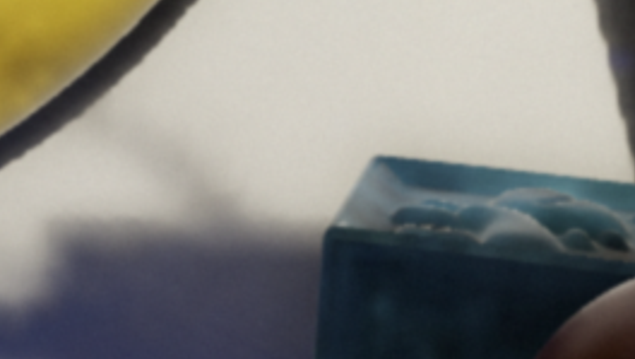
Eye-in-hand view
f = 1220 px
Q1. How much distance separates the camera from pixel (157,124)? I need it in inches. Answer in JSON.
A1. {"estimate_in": 8.6}

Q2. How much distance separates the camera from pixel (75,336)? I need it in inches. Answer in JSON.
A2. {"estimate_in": 9.0}

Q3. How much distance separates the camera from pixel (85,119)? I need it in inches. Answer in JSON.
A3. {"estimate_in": 8.7}

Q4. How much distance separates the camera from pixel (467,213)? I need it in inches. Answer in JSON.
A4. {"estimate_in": 7.2}

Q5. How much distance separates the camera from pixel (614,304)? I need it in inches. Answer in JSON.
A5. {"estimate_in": 5.5}

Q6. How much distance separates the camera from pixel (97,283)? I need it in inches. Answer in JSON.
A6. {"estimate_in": 8.9}

